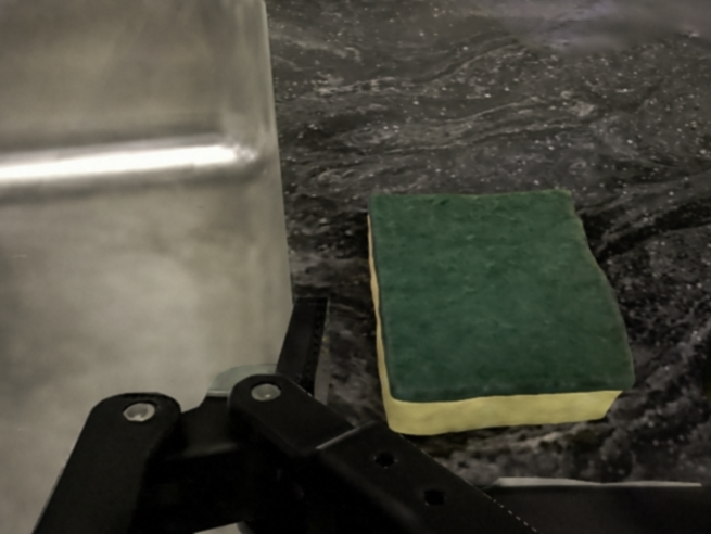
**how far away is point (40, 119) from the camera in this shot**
Approx. 460 millimetres.

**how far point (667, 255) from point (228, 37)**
Approx. 293 millimetres.

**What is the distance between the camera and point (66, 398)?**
Approx. 380 millimetres.

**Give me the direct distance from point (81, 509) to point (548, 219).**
Approx. 181 millimetres.

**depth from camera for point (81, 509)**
Approx. 88 millimetres.

